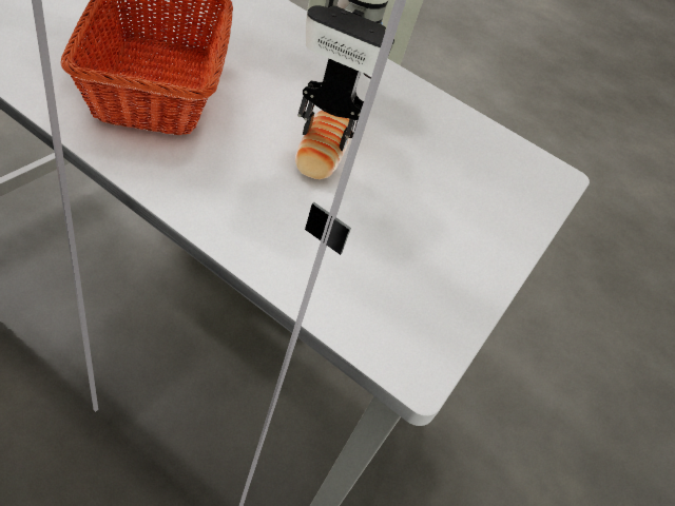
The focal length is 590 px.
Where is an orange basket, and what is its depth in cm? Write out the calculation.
Position in the image: (146, 102)
Edges: (62, 67), (223, 67)
Size in pixels = 223 - 62 = 161 px
Actual size: about 19.7 cm
Distance = focal length * actual size / size in pixels = 590 * 19.7 / 161 = 72.2 cm
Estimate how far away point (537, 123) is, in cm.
255.6
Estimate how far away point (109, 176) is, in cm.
74.2
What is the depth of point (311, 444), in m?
1.353
